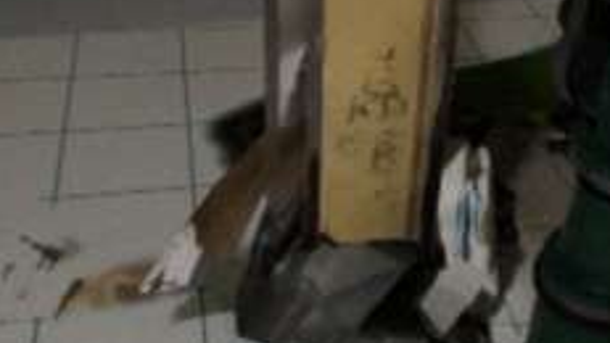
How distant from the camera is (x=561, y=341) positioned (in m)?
0.869

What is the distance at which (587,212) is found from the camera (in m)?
0.797

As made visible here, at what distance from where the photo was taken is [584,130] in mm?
793

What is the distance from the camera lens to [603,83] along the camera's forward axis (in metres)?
0.721

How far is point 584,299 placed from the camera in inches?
32.30

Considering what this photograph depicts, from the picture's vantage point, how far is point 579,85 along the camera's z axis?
2.484 feet

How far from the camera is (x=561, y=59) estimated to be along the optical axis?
30.26 inches
